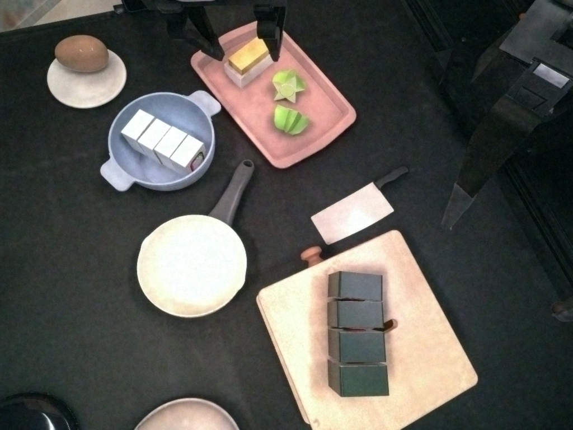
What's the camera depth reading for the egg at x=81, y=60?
16.0 inches
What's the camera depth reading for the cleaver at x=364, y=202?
16.7 inches
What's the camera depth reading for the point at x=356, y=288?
9.8 inches
